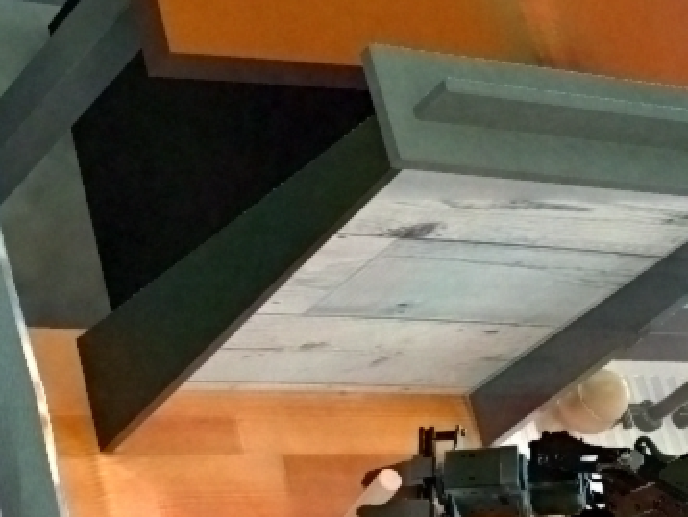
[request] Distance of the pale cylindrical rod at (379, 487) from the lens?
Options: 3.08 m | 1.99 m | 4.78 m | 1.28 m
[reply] 1.28 m
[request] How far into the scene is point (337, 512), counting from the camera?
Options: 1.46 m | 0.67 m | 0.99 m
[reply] 1.46 m
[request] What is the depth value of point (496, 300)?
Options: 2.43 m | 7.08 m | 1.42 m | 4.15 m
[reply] 1.42 m
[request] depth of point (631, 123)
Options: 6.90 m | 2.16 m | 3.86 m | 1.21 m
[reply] 1.21 m
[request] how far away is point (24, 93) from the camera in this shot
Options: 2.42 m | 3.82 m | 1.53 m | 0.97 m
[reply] 1.53 m
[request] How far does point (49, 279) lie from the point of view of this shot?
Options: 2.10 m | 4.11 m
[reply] 2.10 m
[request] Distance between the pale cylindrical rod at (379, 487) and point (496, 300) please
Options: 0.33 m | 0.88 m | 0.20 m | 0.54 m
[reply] 0.20 m
